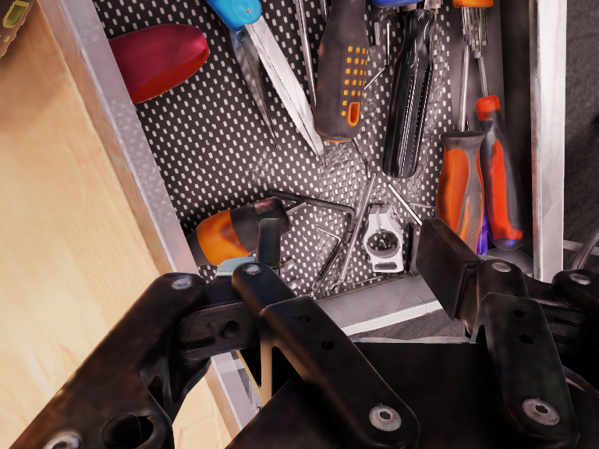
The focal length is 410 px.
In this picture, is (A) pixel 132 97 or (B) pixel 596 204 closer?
(A) pixel 132 97

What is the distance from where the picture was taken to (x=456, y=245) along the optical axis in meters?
0.135

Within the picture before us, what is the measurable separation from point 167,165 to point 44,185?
12.5cm

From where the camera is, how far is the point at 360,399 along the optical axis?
0.068 meters

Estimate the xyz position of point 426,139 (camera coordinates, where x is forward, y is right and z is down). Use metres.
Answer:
(0.303, 0.093, -0.063)

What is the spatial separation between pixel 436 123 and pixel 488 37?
6.6cm

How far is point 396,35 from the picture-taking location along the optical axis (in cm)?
27.4

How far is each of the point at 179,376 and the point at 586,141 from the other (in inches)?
53.53

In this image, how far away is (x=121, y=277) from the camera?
0.184 meters

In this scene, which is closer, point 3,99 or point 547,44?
point 3,99

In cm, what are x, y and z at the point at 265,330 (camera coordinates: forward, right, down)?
(9.1, -0.7, 2.3)

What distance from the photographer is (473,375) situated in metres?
0.082

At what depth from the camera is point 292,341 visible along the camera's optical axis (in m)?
0.080

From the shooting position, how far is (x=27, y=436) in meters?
0.064

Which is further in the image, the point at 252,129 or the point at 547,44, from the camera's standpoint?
the point at 252,129

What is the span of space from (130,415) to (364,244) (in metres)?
0.260

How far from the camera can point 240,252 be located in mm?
282
